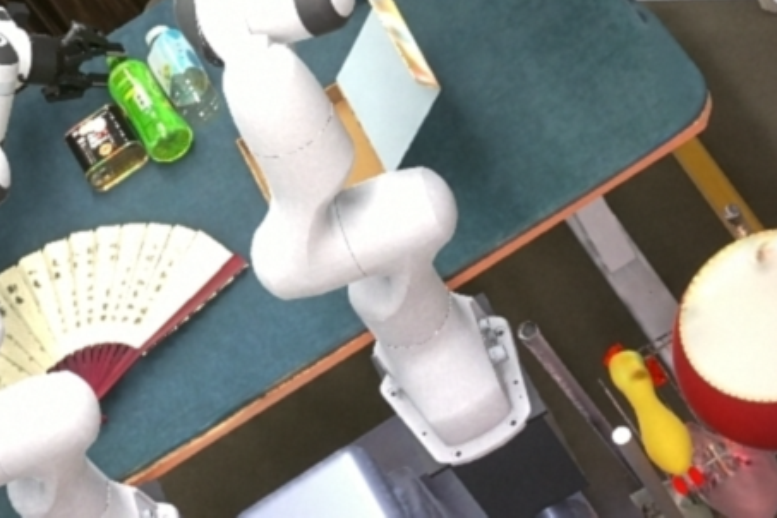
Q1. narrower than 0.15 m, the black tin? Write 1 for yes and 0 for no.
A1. 1

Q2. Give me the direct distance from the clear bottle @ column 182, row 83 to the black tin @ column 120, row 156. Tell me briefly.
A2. 0.14 m or so.

